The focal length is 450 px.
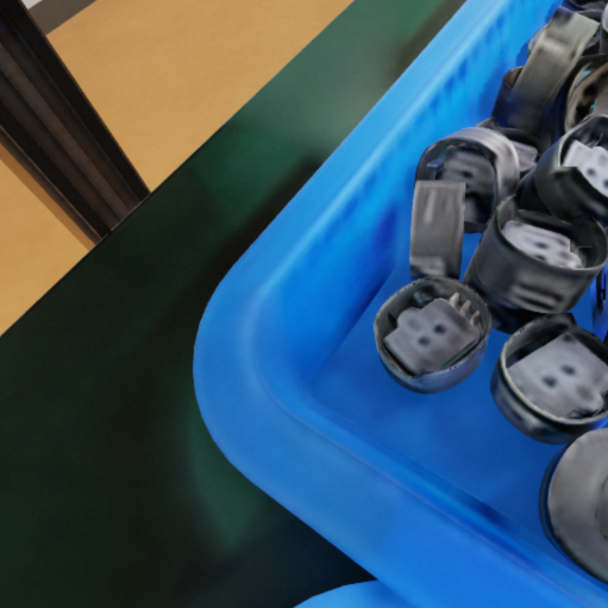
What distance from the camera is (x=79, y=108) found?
49.1 cm

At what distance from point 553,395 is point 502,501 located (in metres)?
0.026

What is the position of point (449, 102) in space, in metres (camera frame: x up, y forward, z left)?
(0.063, 0.141, -0.045)

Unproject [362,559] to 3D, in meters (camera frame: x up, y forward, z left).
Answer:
(-0.041, 0.071, -0.009)

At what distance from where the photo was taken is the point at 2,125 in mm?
447

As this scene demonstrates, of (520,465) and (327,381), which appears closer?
(520,465)

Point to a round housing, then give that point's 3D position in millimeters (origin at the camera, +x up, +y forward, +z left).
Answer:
[520, 243], at (14, 105, -51)

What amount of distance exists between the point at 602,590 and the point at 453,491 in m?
0.030

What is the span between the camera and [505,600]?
0.208ft

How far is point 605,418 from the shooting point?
88 millimetres

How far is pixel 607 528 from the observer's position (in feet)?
0.262

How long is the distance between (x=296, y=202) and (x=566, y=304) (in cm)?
6.9

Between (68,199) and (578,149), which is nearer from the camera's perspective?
(578,149)

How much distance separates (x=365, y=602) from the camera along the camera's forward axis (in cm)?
6.9

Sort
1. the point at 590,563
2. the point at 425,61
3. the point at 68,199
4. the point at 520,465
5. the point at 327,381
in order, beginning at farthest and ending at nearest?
the point at 68,199 → the point at 425,61 → the point at 327,381 → the point at 520,465 → the point at 590,563

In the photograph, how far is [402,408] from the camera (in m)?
0.111

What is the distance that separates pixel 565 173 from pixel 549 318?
34 mm

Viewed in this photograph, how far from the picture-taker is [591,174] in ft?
0.364
